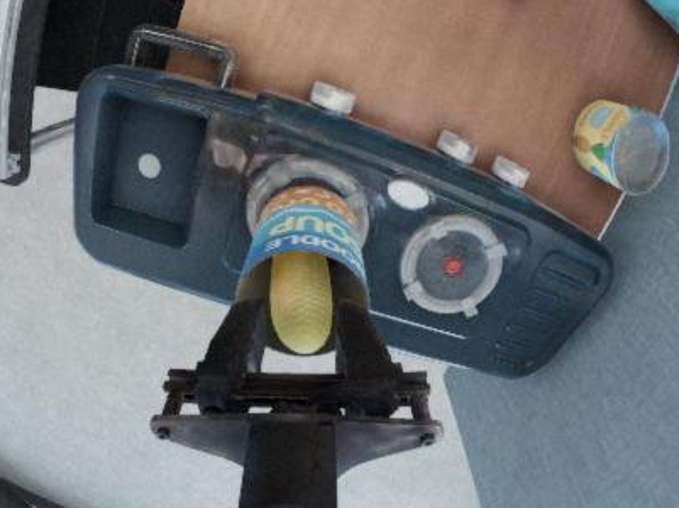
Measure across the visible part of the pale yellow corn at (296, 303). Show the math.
Real size ≈ 3.0 cm
Endpoints: (270, 303), (331, 303)
Size in the image = 331 − 270 = 61 px
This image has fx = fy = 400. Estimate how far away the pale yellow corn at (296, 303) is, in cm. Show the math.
Depth = focal length × real size / size in the image = 400 × 3.0 / 61 = 19.7 cm
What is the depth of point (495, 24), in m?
0.22
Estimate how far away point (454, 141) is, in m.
0.24
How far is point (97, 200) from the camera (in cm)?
25.7
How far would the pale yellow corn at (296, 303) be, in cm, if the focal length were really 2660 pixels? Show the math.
Depth = focal length × real size / size in the image = 2660 × 3.0 / 61 = 130.8 cm
